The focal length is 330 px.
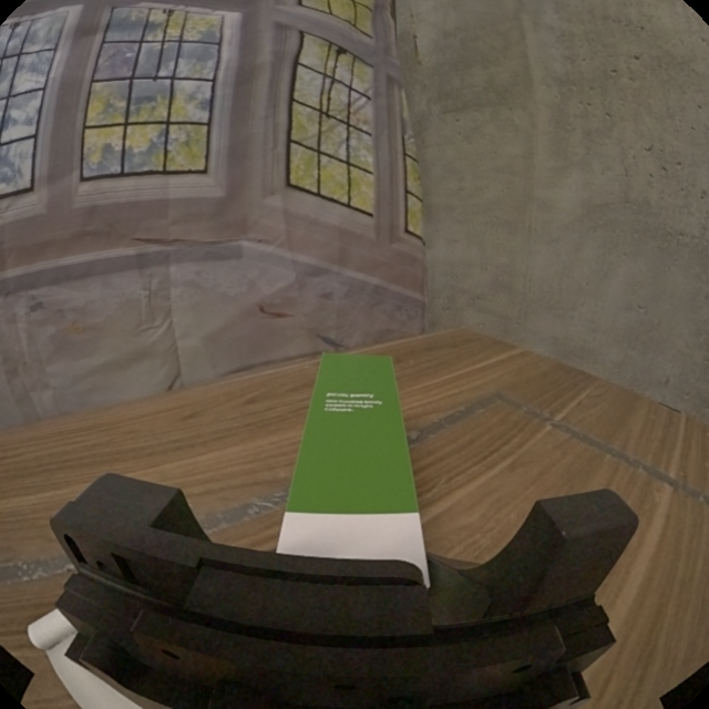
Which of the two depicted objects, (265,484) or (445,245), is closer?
(265,484)

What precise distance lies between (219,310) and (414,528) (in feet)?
1.305

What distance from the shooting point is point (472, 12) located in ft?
1.435

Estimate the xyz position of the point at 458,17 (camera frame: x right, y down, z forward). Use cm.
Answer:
(24.5, -79.9, 47.0)

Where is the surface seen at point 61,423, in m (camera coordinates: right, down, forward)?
(-0.389, 0.092, 0.315)

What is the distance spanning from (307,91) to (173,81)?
0.206 meters

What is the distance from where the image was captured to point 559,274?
1.719 feet

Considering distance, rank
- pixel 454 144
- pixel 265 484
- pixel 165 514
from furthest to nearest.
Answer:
pixel 454 144 > pixel 265 484 > pixel 165 514

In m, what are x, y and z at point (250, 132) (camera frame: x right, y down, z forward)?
(-0.142, -0.304, 0.371)

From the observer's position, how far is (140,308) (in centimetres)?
36.4

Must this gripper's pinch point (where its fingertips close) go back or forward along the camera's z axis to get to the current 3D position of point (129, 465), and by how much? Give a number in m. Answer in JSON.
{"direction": "forward", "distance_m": 0.131}

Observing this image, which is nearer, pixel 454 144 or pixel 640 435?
pixel 640 435

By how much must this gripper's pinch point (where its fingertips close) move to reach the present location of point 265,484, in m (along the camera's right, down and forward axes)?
(-0.077, 0.019, 0.131)

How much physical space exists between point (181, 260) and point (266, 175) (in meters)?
0.166

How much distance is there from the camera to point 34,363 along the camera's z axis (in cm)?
29.3

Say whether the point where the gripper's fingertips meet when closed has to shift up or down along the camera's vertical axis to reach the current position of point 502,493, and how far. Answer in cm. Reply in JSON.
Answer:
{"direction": "down", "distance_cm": 2.7}

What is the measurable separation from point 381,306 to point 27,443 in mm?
602

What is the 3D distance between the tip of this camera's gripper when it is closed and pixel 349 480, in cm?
3.9

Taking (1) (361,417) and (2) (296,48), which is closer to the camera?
(1) (361,417)

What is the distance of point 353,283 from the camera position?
1.770ft

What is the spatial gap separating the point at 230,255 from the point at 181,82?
10.03 inches

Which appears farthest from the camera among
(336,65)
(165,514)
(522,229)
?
(522,229)

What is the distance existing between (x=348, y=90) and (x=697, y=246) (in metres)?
0.617

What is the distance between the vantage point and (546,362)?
537 mm

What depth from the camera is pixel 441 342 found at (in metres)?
0.624

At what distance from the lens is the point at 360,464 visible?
152mm

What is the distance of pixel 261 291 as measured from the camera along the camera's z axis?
1.498ft
